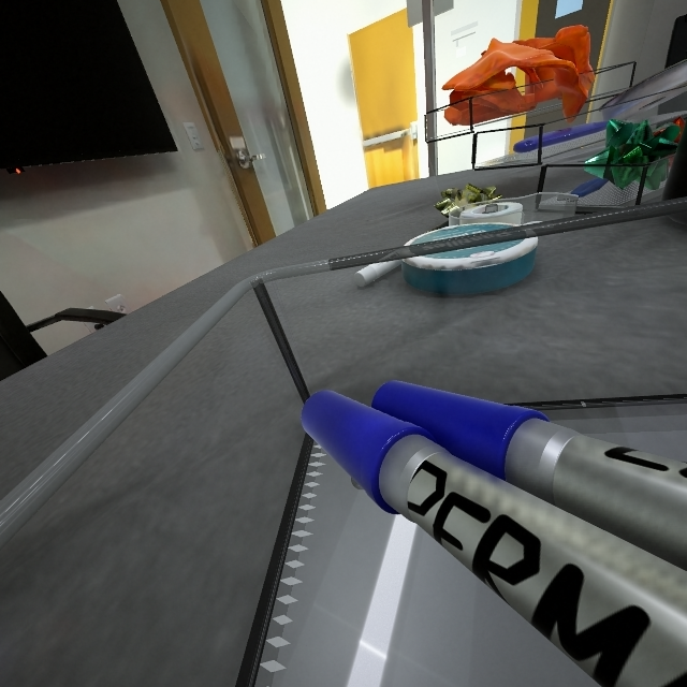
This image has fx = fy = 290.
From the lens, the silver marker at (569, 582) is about 2.8 cm away.
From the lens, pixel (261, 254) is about 35.5 cm away.
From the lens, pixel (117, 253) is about 126.3 cm away.
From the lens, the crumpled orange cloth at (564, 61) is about 26.4 cm away.
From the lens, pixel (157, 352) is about 18.4 cm away.
